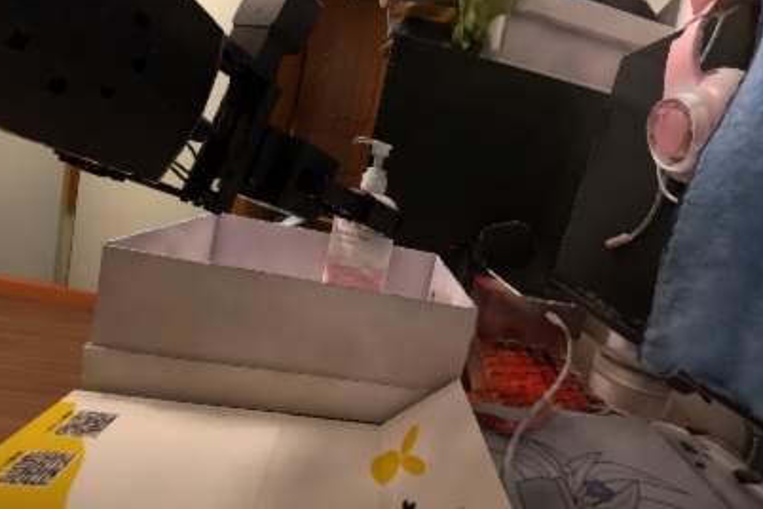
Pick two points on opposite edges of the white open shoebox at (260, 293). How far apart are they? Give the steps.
Physical size ≈ 26.8 cm
Opposite edges: (99, 272), (474, 321)
Size in the image = √((474 - 99)² + (321 - 272)²) = 378 px
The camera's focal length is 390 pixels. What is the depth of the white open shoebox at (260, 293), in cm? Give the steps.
Distance from the camera = focal length · physical size / size in the image = 390 · 26.8 / 378 = 27.7 cm
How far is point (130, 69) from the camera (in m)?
0.138
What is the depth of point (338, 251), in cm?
41.1
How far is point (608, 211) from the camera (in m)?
0.483
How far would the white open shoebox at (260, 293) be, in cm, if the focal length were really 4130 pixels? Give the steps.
Distance from the camera = focal length · physical size / size in the image = 4130 · 26.8 / 378 = 292.8 cm
